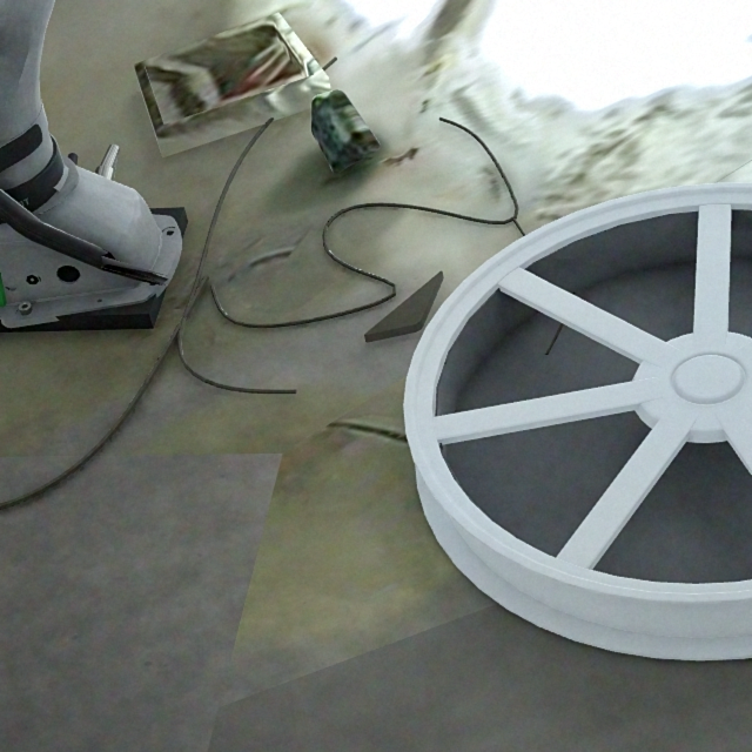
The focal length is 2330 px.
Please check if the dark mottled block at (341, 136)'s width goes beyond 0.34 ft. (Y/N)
N
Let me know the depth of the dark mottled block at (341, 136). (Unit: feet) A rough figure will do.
8
